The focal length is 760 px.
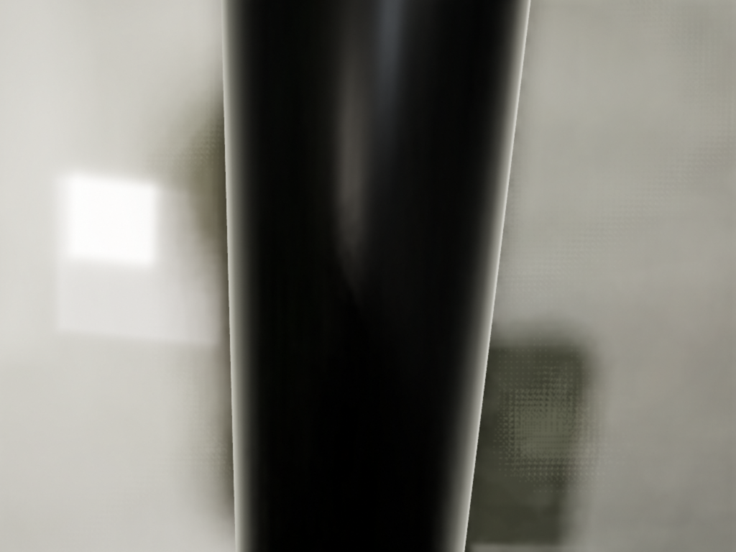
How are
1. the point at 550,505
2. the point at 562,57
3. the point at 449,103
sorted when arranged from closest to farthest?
the point at 449,103
the point at 562,57
the point at 550,505

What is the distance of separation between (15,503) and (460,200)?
0.09 metres

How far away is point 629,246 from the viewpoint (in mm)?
103

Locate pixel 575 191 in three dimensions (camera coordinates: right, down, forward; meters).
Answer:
(0.027, -0.011, 0.099)

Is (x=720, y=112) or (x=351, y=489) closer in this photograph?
(x=351, y=489)

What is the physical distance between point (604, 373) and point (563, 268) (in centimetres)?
1.9

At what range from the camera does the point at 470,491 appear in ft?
0.28

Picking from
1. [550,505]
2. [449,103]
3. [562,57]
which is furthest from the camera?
[550,505]

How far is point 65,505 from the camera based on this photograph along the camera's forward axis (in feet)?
0.38

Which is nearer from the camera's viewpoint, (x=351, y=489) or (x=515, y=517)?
(x=351, y=489)

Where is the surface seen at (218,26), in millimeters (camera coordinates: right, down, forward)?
(-18, -29, 89)

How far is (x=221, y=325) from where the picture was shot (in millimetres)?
104

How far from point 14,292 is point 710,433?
103 mm

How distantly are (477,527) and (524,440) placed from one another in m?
0.02

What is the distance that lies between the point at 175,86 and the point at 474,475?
0.07 m

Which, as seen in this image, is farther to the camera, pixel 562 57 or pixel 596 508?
pixel 596 508

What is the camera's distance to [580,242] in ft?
0.34

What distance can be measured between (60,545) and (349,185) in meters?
0.09

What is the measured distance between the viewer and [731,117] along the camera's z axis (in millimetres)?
97

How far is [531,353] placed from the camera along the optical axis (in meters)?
0.11

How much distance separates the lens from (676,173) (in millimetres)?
99

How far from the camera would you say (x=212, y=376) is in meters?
0.11

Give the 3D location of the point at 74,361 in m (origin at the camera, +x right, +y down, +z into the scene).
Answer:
(-0.041, 0.012, 0.105)
